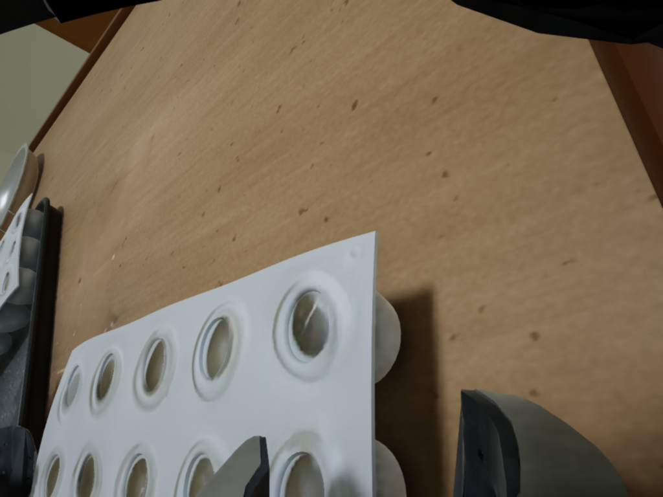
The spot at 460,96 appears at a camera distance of 21.3 centimetres.
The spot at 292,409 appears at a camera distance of 16.3 centimetres.
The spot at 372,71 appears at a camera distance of 26.3 centimetres.
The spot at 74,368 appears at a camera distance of 32.7 centimetres.
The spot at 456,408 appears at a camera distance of 17.0 centimetres.
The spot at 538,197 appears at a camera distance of 17.2 centimetres.
